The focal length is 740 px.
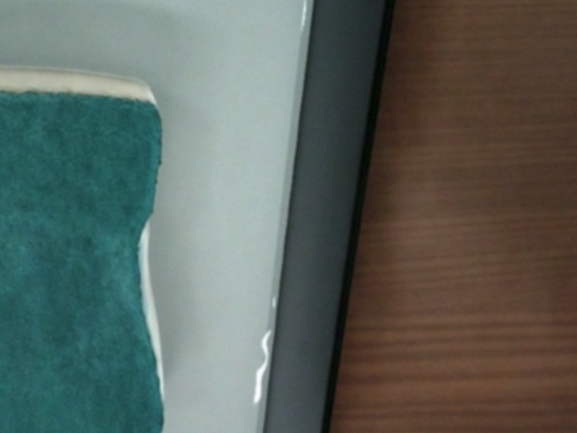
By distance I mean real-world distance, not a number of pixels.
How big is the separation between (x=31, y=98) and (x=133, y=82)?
28 millimetres

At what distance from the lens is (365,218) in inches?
8.25

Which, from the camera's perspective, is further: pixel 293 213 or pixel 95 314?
pixel 293 213

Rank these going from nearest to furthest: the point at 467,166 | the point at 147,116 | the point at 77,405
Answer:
the point at 147,116 → the point at 77,405 → the point at 467,166

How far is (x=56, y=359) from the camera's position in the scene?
0.574 ft

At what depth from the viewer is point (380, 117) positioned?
200mm

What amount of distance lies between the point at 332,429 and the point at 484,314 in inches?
2.34

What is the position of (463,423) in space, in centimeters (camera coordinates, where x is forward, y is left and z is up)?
(24.0, -5.7, -6.7)

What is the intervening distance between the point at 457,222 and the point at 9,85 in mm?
125

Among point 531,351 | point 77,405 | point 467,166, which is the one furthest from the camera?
point 531,351

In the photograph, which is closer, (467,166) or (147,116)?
(147,116)

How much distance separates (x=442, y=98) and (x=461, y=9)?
23 mm

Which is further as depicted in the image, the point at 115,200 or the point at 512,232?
the point at 512,232

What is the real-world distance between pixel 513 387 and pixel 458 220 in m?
0.064

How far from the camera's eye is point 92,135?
0.519 ft

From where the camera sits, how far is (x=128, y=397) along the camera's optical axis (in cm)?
18.2

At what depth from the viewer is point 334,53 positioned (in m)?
0.169

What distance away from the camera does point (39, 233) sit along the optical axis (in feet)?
0.537

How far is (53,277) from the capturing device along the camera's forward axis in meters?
0.168

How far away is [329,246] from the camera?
173mm

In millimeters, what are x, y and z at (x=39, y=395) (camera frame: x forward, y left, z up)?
(178, 59, -43)

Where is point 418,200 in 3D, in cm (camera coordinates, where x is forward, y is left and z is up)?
(21.0, -3.7, 0.4)

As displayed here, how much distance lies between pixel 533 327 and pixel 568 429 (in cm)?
4.4
